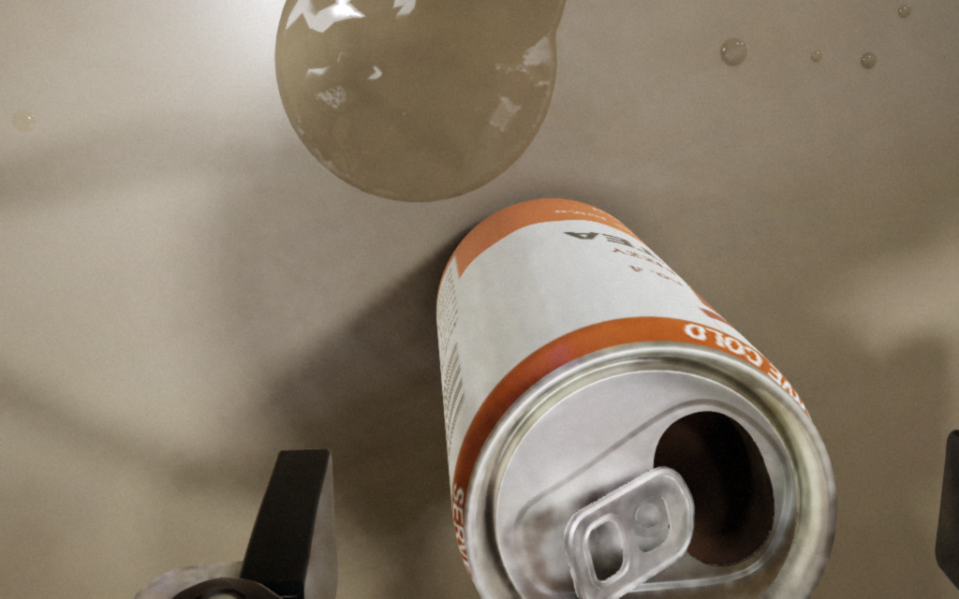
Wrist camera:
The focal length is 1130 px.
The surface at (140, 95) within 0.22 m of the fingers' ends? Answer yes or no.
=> Yes.
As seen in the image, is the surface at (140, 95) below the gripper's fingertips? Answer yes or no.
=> No.
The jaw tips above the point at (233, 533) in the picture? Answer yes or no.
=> Yes.
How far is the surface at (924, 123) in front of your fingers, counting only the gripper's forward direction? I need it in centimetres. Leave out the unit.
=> 12.8
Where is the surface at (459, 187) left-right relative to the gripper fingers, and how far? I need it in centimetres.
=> left: 2.1
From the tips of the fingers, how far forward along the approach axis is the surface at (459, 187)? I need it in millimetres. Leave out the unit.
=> 125
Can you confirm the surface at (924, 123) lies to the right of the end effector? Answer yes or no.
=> Yes.
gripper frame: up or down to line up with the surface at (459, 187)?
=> up
